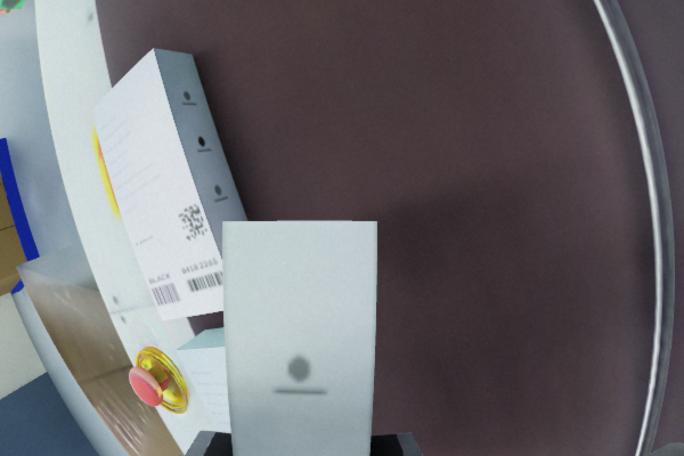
Aligning the TCP with the red stop button requires a shift to the left.
To be level with the red stop button, the gripper must still advance 19.2 cm.
